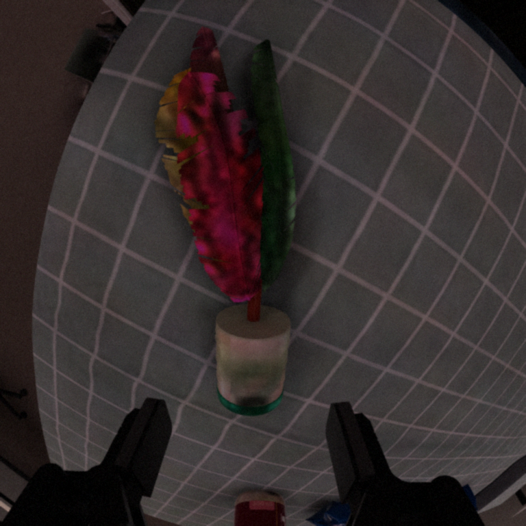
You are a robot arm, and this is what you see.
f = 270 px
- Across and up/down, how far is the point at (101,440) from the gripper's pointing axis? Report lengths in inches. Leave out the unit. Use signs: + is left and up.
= [6.3, -5.6]
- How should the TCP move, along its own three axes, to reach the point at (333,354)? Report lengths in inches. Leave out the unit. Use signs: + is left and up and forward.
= [-2.1, -0.6, 2.6]
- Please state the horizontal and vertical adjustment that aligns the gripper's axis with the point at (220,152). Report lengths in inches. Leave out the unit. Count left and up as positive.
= [0.4, 4.0]
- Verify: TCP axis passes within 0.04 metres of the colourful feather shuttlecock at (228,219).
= No
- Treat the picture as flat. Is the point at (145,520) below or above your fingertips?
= Below
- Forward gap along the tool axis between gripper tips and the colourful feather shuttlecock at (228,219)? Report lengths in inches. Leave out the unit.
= 1.2
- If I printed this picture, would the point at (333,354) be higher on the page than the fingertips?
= Yes
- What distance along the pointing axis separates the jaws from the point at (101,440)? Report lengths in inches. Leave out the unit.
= 2.6
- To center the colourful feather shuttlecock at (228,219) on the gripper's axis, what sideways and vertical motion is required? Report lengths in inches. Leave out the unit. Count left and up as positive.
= [0.3, 3.0]
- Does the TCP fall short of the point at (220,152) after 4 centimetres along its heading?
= No
